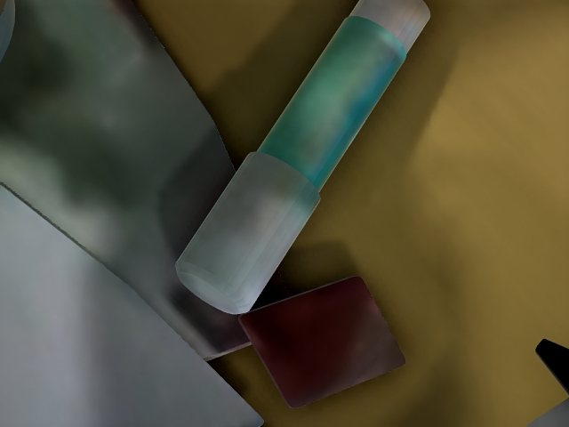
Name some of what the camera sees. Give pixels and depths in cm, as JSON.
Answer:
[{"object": "small red card", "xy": [338, 343], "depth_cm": 52.7}]

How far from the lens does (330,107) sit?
522 millimetres

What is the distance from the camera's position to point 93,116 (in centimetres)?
53.6

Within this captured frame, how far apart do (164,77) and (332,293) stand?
2.97 inches

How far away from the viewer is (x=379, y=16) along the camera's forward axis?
531 millimetres

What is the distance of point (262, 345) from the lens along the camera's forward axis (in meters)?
0.521

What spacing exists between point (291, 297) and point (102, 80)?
79 mm

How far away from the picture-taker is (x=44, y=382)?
1.709 feet

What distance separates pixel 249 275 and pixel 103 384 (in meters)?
0.051

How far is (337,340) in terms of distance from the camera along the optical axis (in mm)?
527

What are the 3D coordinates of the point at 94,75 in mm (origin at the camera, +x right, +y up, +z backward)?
(-52, 38, -538)

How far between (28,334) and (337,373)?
0.272ft

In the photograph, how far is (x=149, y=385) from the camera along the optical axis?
52.1cm

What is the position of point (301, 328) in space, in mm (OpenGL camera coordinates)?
(5, -31, -524)

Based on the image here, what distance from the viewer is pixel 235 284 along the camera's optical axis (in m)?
0.505
